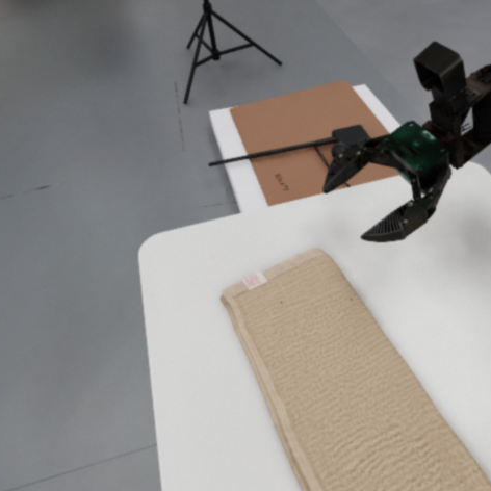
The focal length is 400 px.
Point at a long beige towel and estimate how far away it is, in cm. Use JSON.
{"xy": [332, 383], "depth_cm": 45.3}
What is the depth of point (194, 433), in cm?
43.1
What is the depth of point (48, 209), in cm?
177.0
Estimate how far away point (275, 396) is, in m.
0.445
